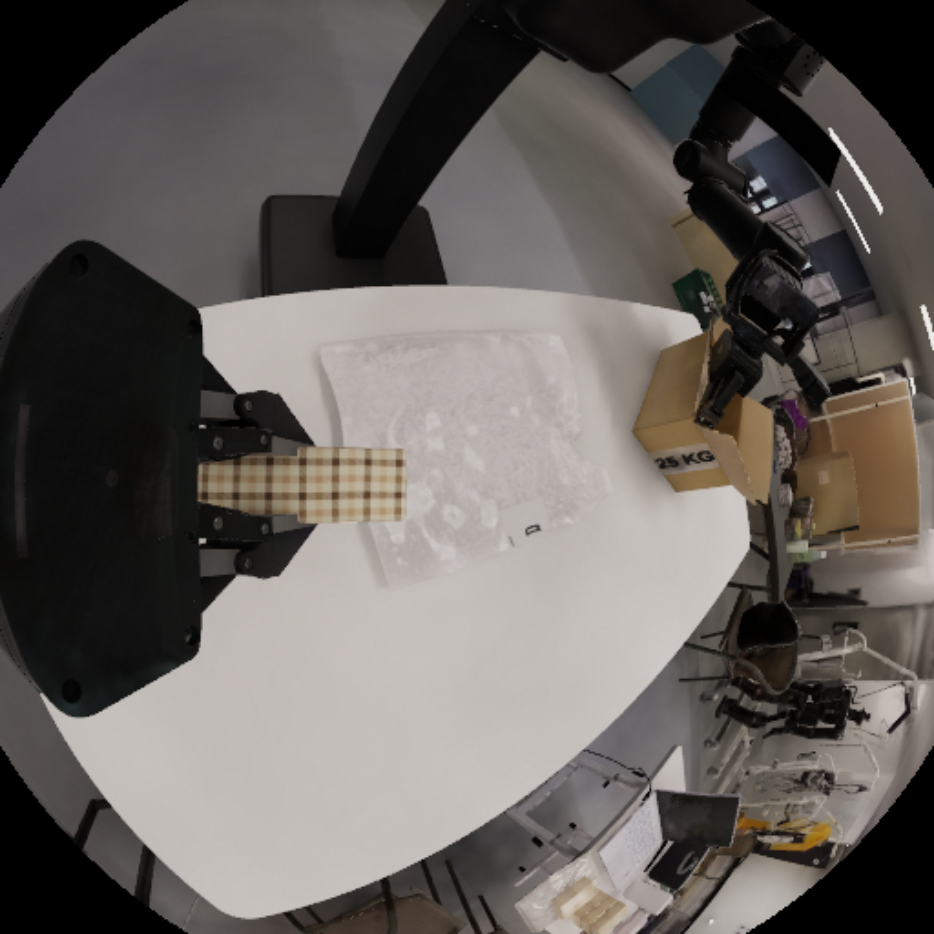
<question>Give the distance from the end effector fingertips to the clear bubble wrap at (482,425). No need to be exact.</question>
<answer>roughly 21 centimetres</answer>
